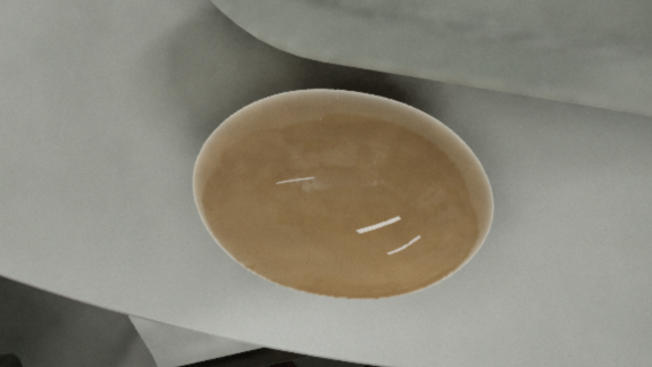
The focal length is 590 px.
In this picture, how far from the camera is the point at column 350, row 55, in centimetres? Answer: Roughly 10.2 cm.
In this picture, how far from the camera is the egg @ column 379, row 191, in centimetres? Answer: Roughly 10.6 cm.
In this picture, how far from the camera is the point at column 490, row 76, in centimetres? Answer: Roughly 10.1 cm.
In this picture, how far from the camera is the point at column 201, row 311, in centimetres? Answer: Roughly 18.8 cm.
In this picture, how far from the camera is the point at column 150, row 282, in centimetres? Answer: Roughly 18.4 cm.
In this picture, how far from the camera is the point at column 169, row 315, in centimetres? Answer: Roughly 19.1 cm.
